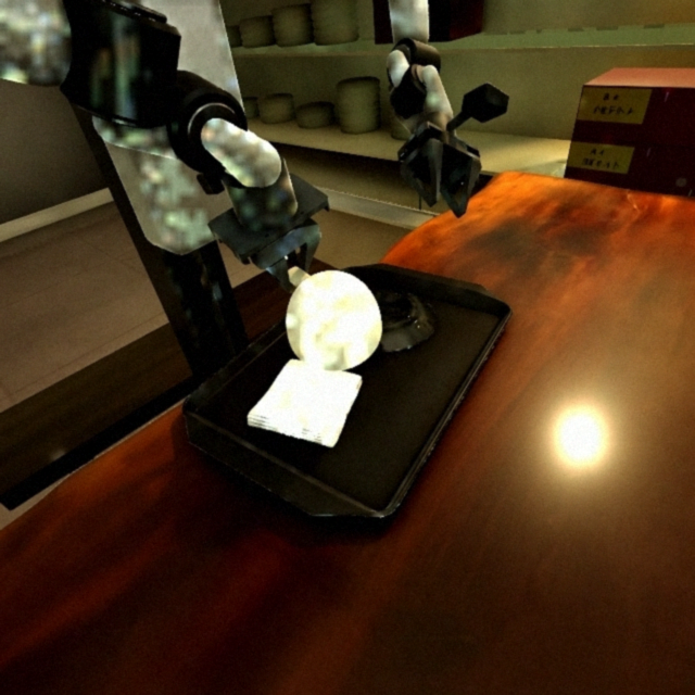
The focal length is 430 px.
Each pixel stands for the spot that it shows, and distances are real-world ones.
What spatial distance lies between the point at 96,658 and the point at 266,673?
0.473 ft

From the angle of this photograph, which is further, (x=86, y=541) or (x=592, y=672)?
(x=86, y=541)

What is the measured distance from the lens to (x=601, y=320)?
2.014 ft

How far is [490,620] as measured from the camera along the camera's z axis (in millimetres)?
345

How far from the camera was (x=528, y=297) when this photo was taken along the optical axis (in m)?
0.68

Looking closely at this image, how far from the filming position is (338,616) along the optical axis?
358 millimetres

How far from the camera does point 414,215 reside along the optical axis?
5.498 ft

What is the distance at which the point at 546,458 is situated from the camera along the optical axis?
45.2 cm

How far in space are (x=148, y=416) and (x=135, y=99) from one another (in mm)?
842

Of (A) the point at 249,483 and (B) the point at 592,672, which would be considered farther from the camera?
(A) the point at 249,483

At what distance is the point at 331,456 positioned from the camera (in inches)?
18.75

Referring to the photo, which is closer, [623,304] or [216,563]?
[216,563]

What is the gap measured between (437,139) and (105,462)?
22.96 inches

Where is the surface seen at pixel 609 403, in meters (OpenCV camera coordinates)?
(0.303, 0.065, 0.499)

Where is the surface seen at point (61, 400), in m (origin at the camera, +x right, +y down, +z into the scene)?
(-0.659, 0.121, 0.995)

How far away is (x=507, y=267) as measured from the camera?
2.456 feet

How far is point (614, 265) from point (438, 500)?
54.1cm
